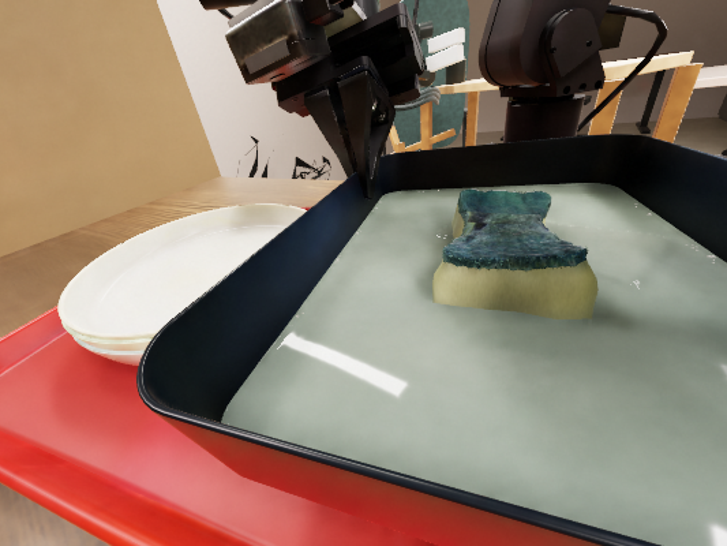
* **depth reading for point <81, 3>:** 441 mm.
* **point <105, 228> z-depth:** 444 mm.
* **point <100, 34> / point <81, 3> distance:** 40 mm.
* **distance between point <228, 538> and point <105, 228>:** 522 mm.
